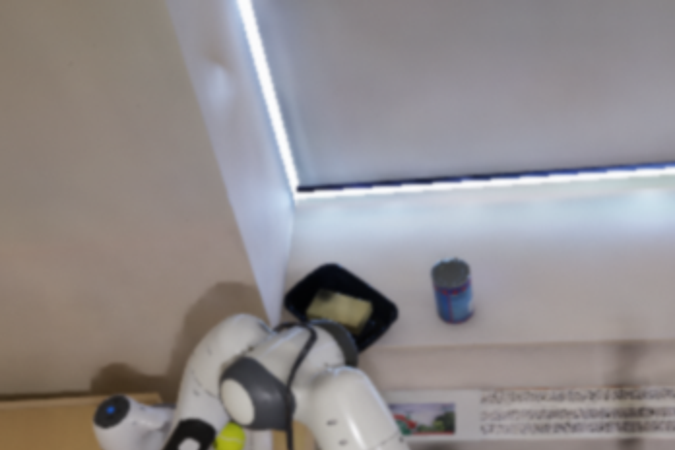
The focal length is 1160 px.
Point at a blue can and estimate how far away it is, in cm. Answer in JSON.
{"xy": [452, 286], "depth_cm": 218.2}
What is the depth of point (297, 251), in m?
2.494
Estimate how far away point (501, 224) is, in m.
2.398
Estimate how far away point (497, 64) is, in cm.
221.0
